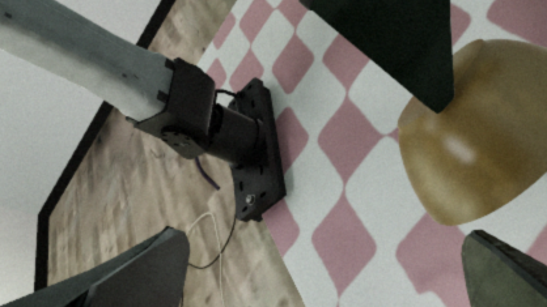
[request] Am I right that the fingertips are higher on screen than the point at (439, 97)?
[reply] no
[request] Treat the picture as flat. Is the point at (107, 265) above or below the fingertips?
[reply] below
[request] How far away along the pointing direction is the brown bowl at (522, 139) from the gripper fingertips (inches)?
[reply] 3.0
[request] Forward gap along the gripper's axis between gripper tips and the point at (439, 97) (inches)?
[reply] 3.9
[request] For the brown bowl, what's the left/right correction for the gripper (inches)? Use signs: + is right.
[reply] 3.6
